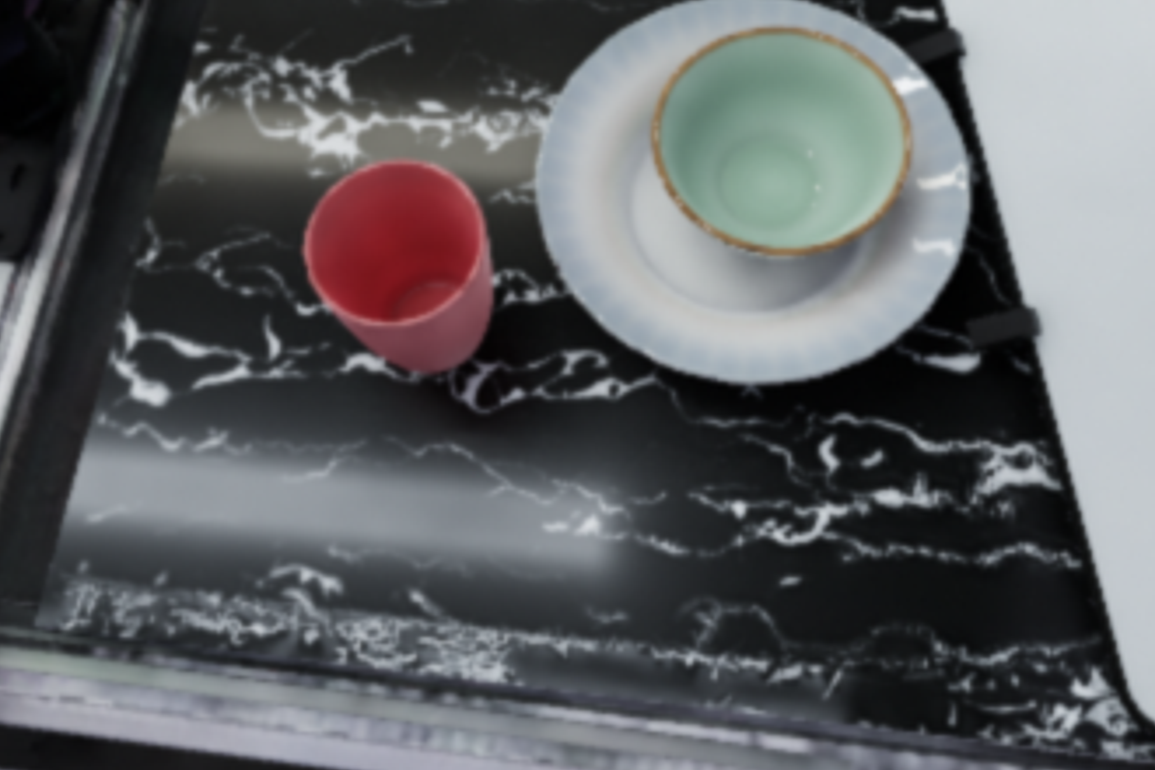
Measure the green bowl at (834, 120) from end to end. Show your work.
Actual size ≈ 12.2 cm
Edges: (651, 143), (913, 143)
Size in pixels = 913 - 651 = 262 px
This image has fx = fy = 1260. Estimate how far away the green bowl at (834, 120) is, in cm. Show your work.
Depth = focal length × actual size / size in pixels = 1260 × 12.2 / 262 = 58.7 cm
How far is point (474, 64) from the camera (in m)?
0.70
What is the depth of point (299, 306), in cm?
64.6
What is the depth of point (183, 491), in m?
0.61
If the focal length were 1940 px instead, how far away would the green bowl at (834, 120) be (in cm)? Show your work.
Depth = focal length × actual size / size in pixels = 1940 × 12.2 / 262 = 90.3 cm
